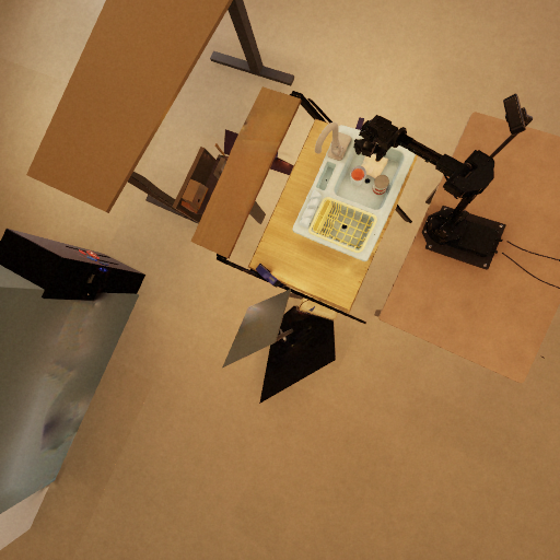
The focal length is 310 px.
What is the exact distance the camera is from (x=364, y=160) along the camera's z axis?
104.9cm

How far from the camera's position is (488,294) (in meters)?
1.001

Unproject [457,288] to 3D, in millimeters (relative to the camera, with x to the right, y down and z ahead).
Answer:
(584, 27, 1019)

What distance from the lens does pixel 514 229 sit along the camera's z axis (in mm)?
1003

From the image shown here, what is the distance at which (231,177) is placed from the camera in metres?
1.088

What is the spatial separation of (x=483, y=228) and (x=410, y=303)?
0.325 m

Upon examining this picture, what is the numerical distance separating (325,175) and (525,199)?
2.130ft

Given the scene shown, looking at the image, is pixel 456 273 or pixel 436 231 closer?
pixel 436 231

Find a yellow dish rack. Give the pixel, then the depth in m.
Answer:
(324, 211), 1.036 m

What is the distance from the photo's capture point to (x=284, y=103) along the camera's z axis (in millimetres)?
1075

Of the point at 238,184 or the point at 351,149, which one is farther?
the point at 238,184

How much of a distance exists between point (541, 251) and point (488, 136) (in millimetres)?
416

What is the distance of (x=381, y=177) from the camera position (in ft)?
3.244

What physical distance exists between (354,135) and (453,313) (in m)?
0.667

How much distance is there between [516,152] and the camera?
3.348 ft

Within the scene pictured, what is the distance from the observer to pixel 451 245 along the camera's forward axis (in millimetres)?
1014

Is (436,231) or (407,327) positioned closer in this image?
(436,231)

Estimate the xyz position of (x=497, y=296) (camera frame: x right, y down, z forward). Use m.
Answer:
(0.697, 0.054, 0.995)
